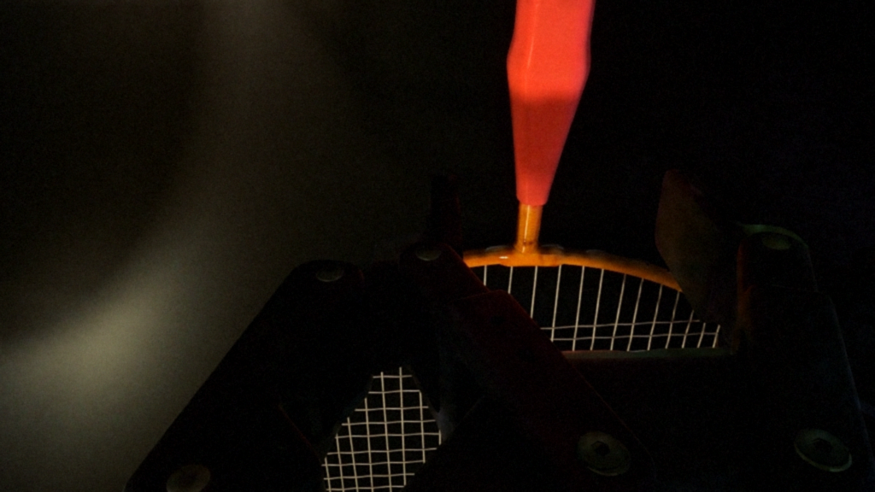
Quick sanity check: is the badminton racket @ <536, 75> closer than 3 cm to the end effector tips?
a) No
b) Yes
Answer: a
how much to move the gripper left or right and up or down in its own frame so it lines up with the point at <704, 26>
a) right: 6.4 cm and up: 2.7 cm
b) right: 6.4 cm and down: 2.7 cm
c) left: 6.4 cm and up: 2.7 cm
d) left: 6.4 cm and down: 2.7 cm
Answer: a
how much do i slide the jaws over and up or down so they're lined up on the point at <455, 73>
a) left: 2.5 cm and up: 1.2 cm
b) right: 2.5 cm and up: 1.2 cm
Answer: a
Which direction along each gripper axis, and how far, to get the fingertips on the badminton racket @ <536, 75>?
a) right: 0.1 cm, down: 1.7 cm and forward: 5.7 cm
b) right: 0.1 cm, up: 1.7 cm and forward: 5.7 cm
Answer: b
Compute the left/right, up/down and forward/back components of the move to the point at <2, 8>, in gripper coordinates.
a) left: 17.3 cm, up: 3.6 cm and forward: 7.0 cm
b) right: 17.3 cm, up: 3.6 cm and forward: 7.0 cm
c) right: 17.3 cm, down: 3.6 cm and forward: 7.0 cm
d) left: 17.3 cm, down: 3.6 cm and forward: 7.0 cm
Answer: a
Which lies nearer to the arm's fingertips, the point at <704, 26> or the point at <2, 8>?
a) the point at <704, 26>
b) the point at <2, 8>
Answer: a
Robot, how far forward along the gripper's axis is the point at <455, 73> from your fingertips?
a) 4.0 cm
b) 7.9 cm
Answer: b
